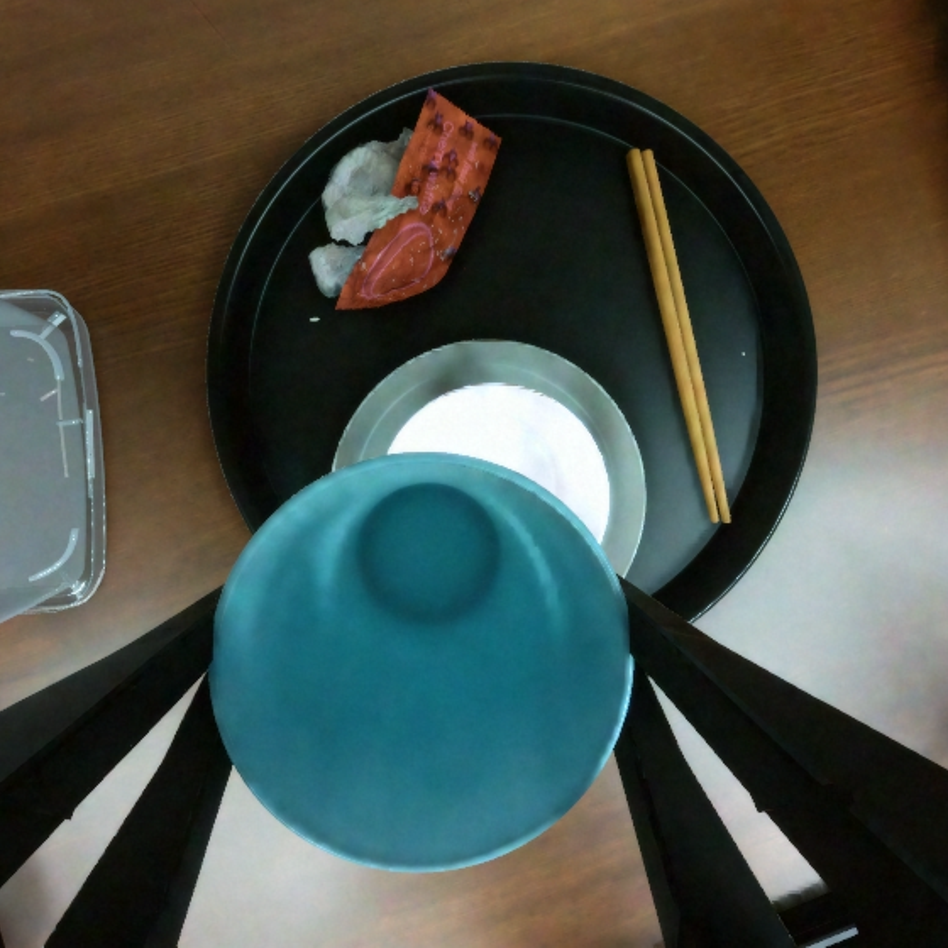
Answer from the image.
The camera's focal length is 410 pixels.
Operator: Identify whether the wooden chopstick at (x=705, y=424) is left or right of the gripper in the image.
Robot: Right
Operator: In the approach direction, what's the distance between the fingertips and the crumpled tissue at (x=356, y=185) (centimetres)? Round it.
Robot: Roughly 20 centimetres
Operator: For alignment with the clear plastic container at (x=92, y=559), would you move the gripper left or right?
Robot: Left
